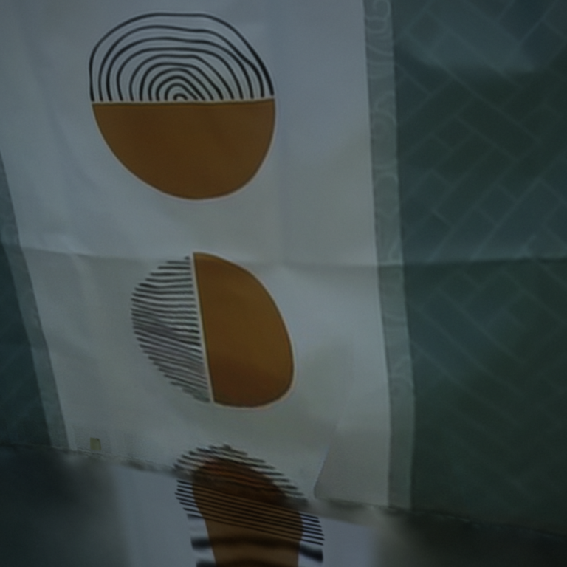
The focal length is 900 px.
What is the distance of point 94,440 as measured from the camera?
91.2 centimetres

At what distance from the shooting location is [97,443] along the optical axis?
0.912m
